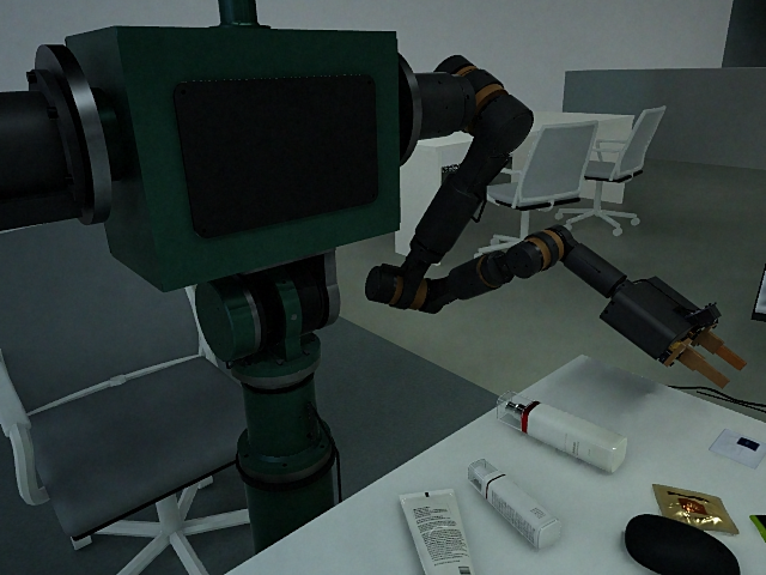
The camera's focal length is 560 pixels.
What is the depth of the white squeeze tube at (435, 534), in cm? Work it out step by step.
Actual span ≈ 5.1 cm
Edges: (414, 540), (462, 528)
Apparent span = √((462 − 414)² + (540 − 528)²) = 49 px
Depth = focal length × actual span ÷ apparent span = 560 × 5.1 ÷ 49 = 58.3 cm
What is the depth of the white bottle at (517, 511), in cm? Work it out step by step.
Actual span ≈ 3.5 cm
Edges: (509, 521), (531, 497)
Apparent span = √((531 − 509)² + (521 − 497)²) = 33 px
Depth = focal length × actual span ÷ apparent span = 560 × 3.5 ÷ 33 = 59.4 cm
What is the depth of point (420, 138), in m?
0.81
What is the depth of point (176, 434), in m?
1.25
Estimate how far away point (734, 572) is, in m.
0.52
